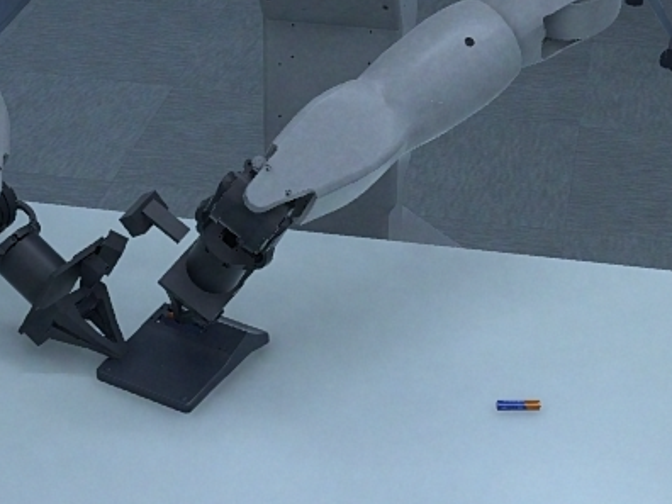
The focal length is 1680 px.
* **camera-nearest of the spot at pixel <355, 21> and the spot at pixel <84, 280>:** The spot at pixel <84, 280>
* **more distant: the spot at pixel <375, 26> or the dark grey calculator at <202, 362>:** The spot at pixel <375, 26>
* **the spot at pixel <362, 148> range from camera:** 1.59 metres
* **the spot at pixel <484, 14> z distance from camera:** 1.66 metres
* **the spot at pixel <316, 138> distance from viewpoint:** 1.58 metres
